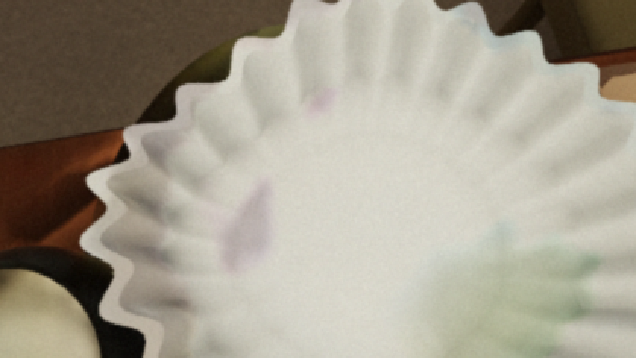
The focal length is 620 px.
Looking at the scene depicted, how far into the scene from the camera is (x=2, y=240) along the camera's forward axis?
0.22 m

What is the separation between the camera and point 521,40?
0.17 metres

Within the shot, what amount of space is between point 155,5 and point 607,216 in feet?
3.74

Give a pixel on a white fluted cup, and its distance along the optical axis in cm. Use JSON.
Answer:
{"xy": [419, 313], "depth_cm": 17.5}

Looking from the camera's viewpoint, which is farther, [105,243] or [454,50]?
[454,50]

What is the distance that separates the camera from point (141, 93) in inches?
43.91

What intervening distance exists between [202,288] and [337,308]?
3.9 centimetres

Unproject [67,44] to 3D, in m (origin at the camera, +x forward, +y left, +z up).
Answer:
(1.157, 0.449, 0.242)

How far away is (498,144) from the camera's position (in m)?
0.18

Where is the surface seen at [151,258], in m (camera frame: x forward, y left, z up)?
(0.170, 0.045, -0.022)

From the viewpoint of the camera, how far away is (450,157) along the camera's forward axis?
18.8 cm

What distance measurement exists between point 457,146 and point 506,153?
0.049 feet

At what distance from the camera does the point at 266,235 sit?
0.603 feet

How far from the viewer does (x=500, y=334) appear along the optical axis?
0.544 ft

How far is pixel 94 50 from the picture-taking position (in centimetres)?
115.0

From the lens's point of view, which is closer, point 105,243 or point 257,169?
point 105,243

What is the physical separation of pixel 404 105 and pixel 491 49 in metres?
0.03
